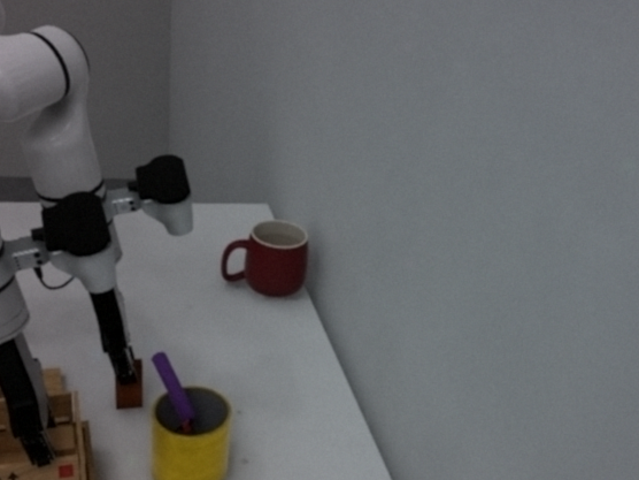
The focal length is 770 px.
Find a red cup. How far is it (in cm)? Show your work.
Position in the image: (270, 252)
Opposite edges: (224, 248), (307, 265)
Span in the image = sqrt((307 - 224)^2 + (265 - 248)^2) = 85 px
Physical span ≈ 11.6 cm
Distance = focal length * physical span / span in the image = 770 * 11.6 / 85 = 105.1 cm
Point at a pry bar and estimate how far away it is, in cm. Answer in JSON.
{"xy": [177, 393], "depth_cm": 75.9}
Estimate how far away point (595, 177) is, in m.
0.494
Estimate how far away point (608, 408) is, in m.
0.492
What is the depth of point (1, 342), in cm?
58.9
